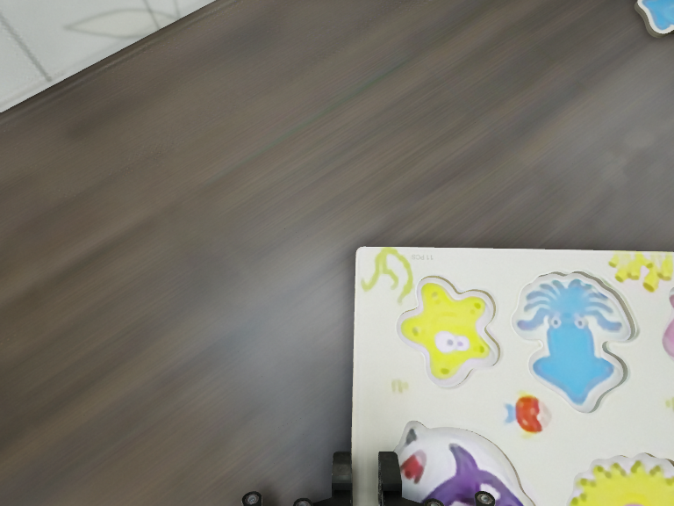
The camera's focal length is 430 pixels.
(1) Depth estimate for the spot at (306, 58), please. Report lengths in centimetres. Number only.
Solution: 27.3
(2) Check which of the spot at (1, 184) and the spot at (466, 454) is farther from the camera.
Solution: spot at (1, 184)
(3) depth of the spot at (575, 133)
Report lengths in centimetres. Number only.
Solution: 25.1
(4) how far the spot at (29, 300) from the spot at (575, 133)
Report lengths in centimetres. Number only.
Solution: 30.9
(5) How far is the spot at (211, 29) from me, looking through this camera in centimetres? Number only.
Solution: 28.2
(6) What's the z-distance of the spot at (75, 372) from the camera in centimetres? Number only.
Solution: 20.8
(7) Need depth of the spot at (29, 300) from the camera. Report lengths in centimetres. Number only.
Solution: 22.1
